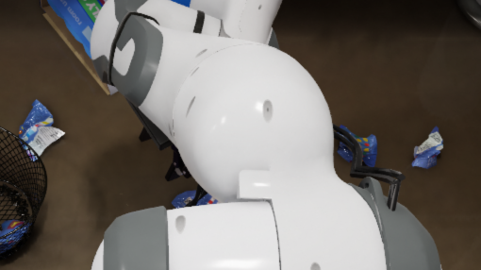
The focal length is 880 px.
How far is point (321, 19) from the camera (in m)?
1.426
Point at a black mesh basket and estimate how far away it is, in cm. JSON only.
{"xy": [25, 210], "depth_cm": 124.7}
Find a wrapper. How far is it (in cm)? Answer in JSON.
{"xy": [429, 160], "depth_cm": 132.7}
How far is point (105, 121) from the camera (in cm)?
131.8
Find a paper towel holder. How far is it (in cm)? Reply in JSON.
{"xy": [465, 5], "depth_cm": 144.7}
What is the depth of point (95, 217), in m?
1.256
